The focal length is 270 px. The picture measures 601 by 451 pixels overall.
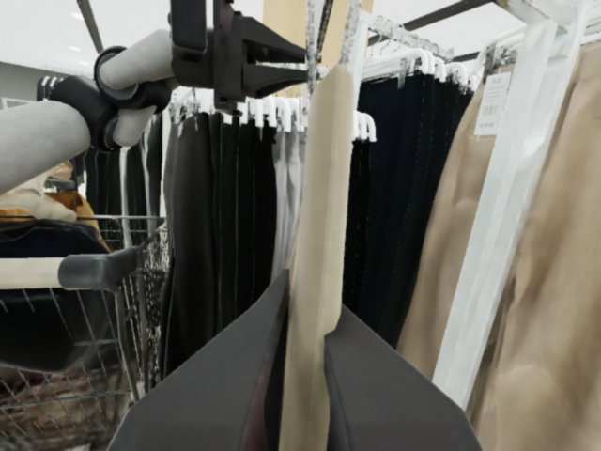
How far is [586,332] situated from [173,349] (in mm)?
662

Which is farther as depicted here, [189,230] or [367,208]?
[367,208]

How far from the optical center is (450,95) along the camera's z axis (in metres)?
0.687

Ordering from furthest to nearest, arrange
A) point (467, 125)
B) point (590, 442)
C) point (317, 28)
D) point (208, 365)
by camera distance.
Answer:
point (467, 125) > point (590, 442) > point (317, 28) > point (208, 365)

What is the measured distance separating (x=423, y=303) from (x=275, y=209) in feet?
1.353

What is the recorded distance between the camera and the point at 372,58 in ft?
2.334

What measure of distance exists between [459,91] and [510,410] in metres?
0.720

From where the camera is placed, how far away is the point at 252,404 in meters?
0.044

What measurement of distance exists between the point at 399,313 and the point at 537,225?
1.365ft

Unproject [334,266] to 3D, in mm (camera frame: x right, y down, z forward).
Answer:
(8, 9, 61)

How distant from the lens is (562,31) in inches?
13.23

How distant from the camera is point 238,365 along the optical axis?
52 mm

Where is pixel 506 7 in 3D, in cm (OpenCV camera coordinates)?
(22.5, -23.8, 29.8)

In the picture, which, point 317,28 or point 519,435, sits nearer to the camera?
point 317,28

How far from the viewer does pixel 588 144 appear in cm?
35.5

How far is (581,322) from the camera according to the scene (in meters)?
0.355

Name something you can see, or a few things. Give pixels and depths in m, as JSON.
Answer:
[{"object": "cart", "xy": [111, 276], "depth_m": 0.268}]

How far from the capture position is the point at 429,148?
667 millimetres
